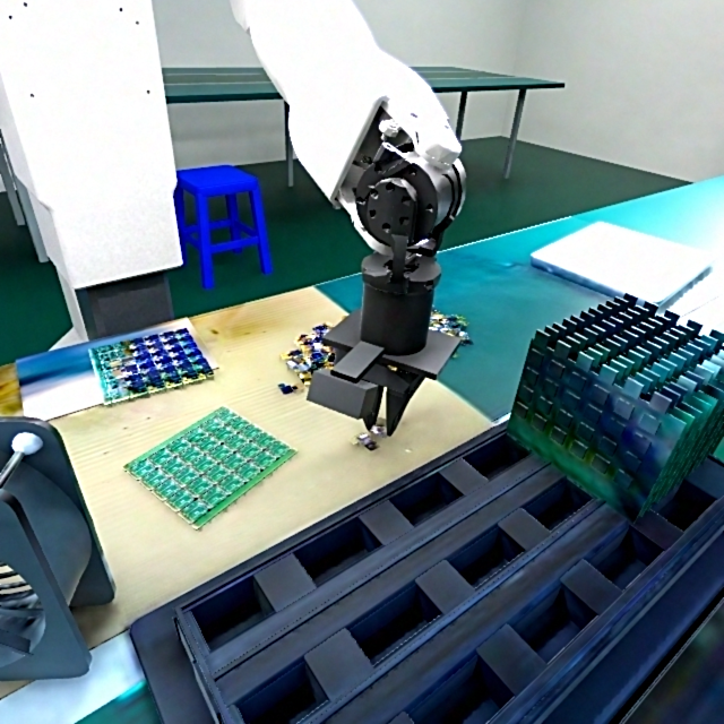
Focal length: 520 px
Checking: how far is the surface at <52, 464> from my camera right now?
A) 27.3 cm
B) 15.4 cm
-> A
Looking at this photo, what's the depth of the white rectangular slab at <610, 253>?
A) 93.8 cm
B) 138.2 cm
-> A
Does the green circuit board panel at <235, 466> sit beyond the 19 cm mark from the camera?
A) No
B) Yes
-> B
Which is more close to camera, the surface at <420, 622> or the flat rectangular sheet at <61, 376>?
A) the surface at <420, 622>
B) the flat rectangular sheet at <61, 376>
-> A
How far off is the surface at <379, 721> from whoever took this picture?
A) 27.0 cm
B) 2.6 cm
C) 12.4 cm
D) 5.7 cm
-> A
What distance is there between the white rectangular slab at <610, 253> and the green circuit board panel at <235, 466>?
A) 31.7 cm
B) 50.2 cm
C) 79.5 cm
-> C
